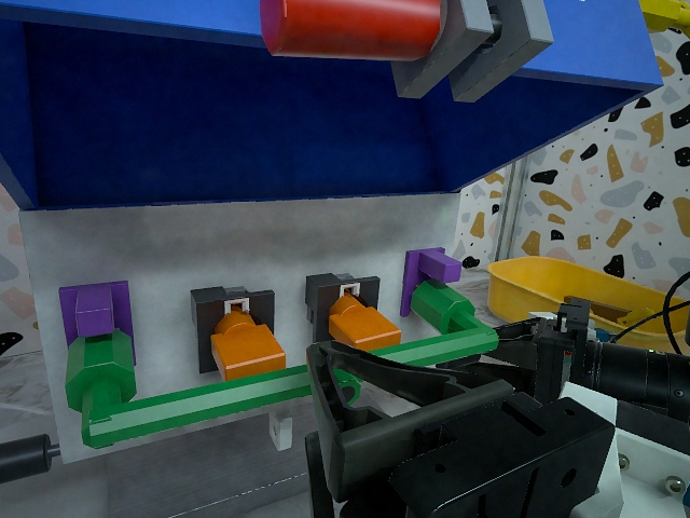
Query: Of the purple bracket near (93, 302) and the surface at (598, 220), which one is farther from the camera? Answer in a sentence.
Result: It would be the surface at (598, 220).
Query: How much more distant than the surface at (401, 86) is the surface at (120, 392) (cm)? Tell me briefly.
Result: Around 7 cm deeper.
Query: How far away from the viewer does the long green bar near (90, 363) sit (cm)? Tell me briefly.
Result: 19 cm.
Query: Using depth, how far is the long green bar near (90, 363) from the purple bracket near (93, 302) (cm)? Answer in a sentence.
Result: They're about 3 cm apart.
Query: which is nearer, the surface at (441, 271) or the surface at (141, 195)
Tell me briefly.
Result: the surface at (141, 195)
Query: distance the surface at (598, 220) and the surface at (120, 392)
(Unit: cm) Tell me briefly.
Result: About 78 cm, straight-line.
